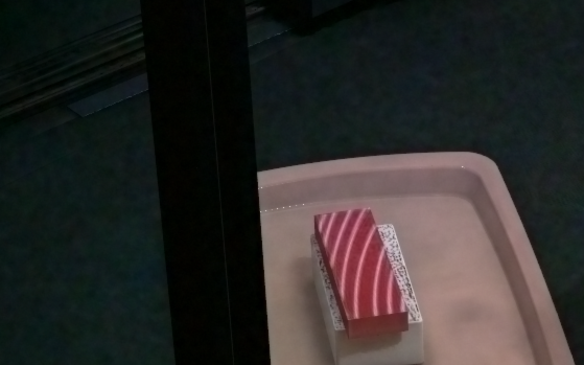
How far do you reckon the red salmon slice at column 370, row 275 is from the spot at pixel column 550, row 299? (in cm) Digits only.
7.9
Depth reading at the red salmon slice at column 370, row 275? (in cm) Digits only.
95.7
What's the depth to the spot at pixel column 270, row 176? (in cm) Digits only.
106.7
Please report the distance between the lens and the spot at pixel column 60, row 0. (in cm) Digits only.
125.4
I'm trying to tell which is farther from the camera, the spot at pixel column 550, row 299 or the spot at pixel column 274, row 132.
spot at pixel column 274, row 132
What is the distance between the camera and the spot at pixel column 559, row 56? (in cm) Digits only.
117.4
How far from the camera would you say the spot at pixel column 106, row 159 is? (in cm) Digits only.
111.4
